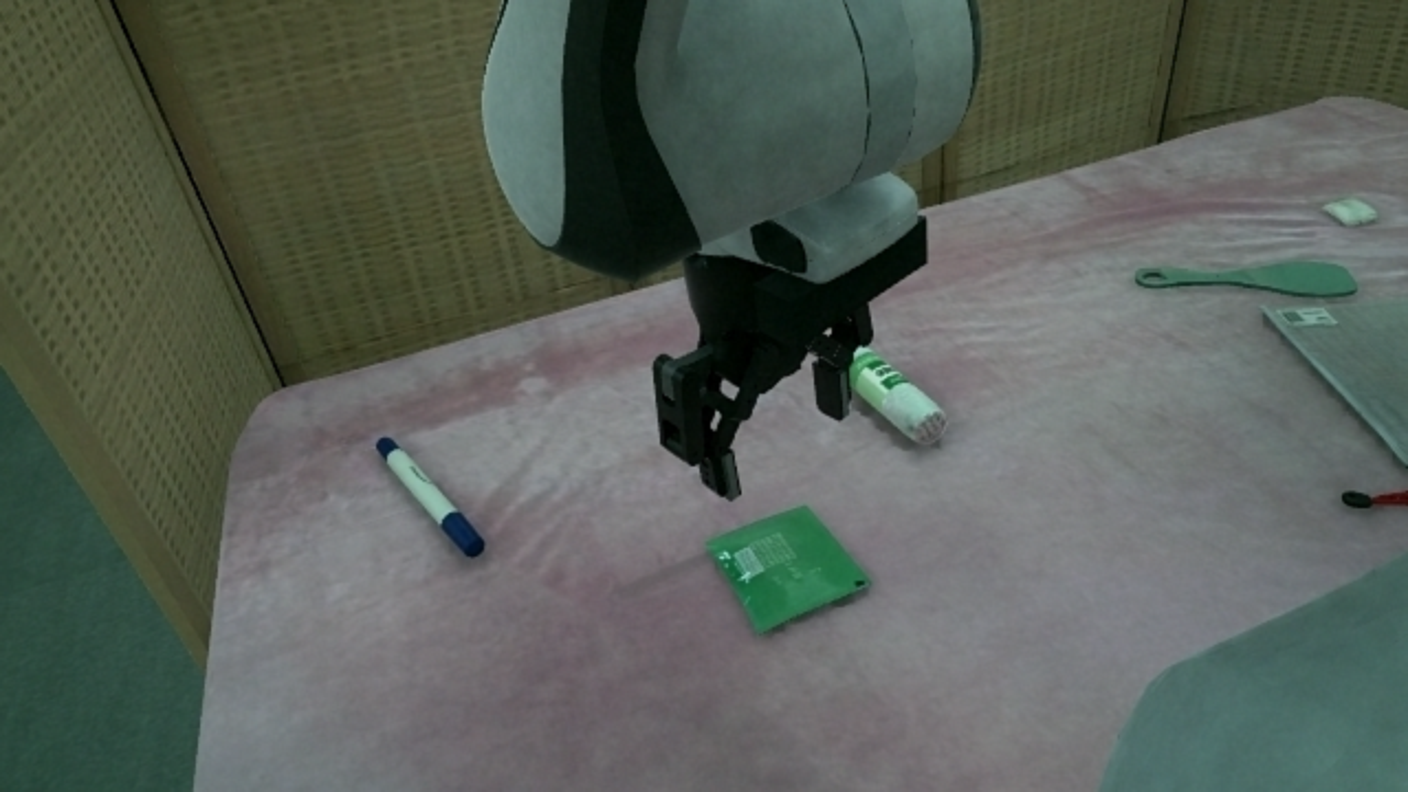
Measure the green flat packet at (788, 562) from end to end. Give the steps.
Real span ≈ 8.4 cm
Edge pixels: (733, 587), (837, 541)
Apparent span = √((837 − 733)² + (587 − 541)²) = 114 px
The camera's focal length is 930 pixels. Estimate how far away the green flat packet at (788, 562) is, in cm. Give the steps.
Distance from the camera = focal length × real span ÷ apparent span = 930 × 8.4 ÷ 114 = 68.5 cm
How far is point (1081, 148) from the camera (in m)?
1.551
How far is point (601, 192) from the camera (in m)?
0.279
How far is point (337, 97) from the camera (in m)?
1.082
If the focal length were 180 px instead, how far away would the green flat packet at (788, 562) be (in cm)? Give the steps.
Distance from the camera = focal length × real span ÷ apparent span = 180 × 8.4 ÷ 114 = 13.3 cm
